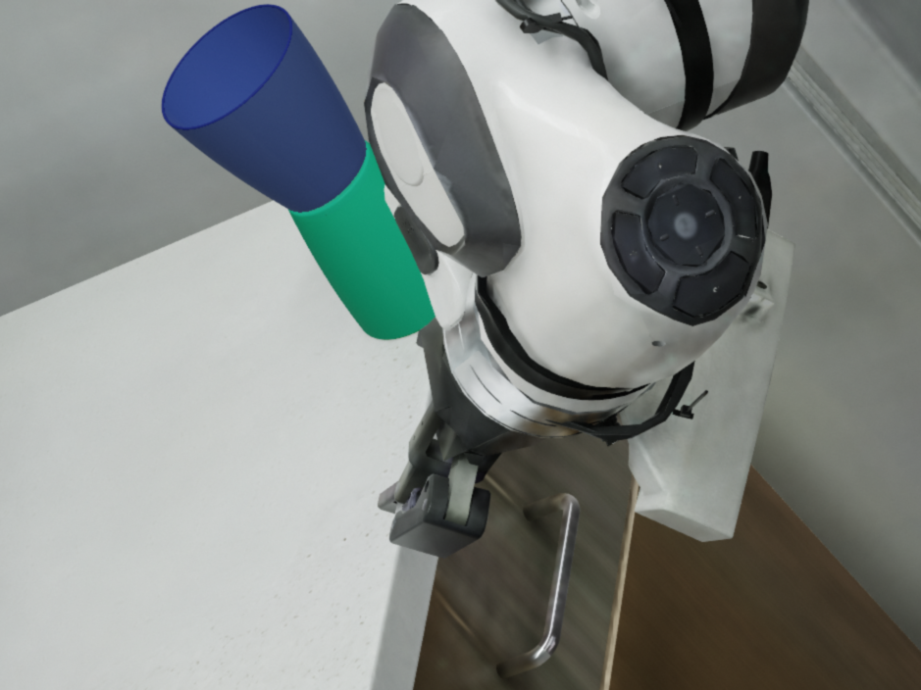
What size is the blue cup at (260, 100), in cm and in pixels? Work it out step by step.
Physical size ≈ 10.2 cm
Endpoints: (199, 39), (346, 187)
Size in pixels = √((346 − 199)² + (187 − 39)²) = 209 px
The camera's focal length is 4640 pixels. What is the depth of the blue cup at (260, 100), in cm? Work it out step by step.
Depth = focal length × physical size / size in pixels = 4640 × 10.2 / 209 = 226.4 cm
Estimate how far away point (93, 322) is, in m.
2.45
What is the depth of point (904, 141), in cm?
242.9
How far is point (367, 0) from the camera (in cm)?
240.3
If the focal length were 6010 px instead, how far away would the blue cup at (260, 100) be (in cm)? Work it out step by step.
Depth = focal length × physical size / size in pixels = 6010 × 10.2 / 209 = 293.3 cm
